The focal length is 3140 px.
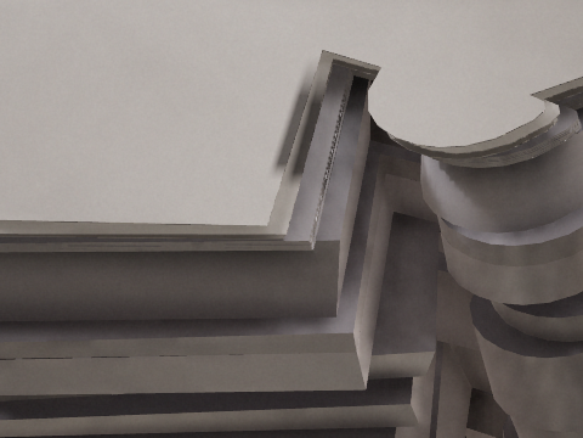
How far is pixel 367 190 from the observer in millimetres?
784

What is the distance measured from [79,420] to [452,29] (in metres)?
0.139

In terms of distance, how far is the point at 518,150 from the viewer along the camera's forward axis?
2.455 feet

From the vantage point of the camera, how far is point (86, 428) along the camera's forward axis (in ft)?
2.658

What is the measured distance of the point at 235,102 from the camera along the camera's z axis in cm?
77.3

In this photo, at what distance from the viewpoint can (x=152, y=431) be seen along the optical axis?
80.7 centimetres

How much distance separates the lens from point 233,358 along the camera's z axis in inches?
29.89

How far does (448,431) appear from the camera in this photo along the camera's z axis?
84.2cm

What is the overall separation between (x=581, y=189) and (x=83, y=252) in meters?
0.122

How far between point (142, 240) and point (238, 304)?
2.8 centimetres

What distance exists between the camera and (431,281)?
78.9cm

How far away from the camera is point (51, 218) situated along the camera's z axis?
75.3 centimetres

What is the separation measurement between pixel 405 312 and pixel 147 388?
2.63 inches

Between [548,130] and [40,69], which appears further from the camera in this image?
[40,69]

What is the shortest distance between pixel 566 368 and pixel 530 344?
11 mm

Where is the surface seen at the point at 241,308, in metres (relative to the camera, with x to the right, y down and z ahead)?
(-0.012, 0.021, 0.755)

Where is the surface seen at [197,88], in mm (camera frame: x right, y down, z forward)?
(-23, -32, 781)

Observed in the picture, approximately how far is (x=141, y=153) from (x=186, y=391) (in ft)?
0.197

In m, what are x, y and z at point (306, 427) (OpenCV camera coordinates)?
(0.004, 0.053, 0.795)
